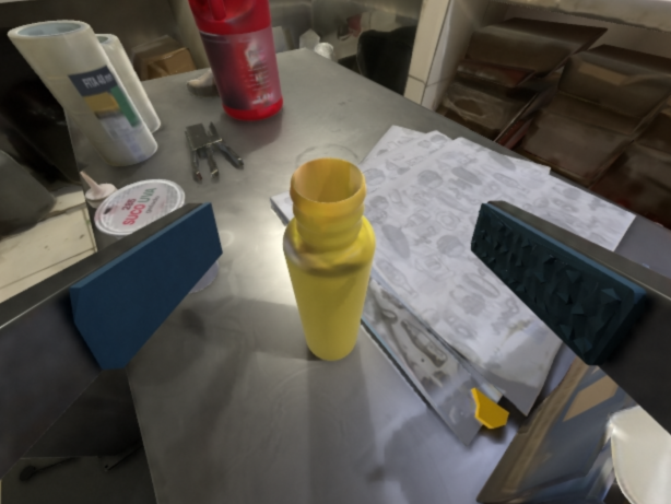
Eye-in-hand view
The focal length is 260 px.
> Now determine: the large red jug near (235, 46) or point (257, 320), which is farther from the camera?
the large red jug near (235, 46)
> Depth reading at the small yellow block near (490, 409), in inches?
9.1 in
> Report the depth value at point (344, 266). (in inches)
5.3 in
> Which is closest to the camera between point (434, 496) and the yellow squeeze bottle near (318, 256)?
the yellow squeeze bottle near (318, 256)
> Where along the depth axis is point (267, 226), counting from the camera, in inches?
14.9 in
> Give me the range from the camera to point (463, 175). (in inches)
17.4 in
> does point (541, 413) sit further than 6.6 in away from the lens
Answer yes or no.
yes
